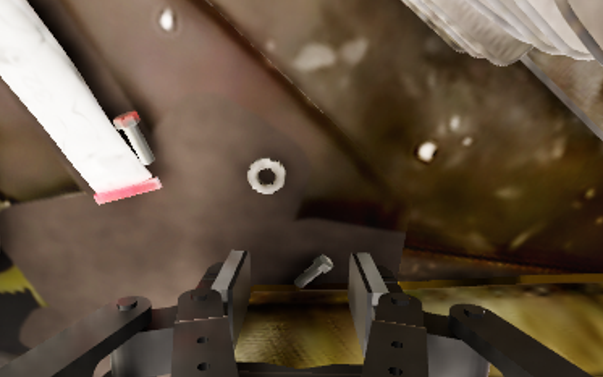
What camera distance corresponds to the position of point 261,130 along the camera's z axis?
15.4 centimetres

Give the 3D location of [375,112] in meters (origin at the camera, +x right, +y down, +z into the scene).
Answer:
(0.027, -0.028, 0.153)

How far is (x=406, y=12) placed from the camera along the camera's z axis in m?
0.14

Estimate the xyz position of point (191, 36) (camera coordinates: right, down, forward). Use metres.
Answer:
(-0.038, -0.052, 0.140)

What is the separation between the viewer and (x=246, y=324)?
154mm

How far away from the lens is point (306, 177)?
163 millimetres

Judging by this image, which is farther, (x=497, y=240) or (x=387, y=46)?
(x=497, y=240)

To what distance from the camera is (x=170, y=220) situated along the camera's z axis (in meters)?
0.17

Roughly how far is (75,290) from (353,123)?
15.4cm

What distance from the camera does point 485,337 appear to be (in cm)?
9.5

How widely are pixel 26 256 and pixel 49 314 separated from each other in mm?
36

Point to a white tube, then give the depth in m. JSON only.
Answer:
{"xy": [20, 28], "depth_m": 0.126}

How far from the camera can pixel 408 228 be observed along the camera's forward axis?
175 mm

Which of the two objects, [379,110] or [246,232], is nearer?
[379,110]

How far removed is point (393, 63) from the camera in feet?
0.48

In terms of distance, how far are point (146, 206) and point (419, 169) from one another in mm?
115

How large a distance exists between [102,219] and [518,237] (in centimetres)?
18.3
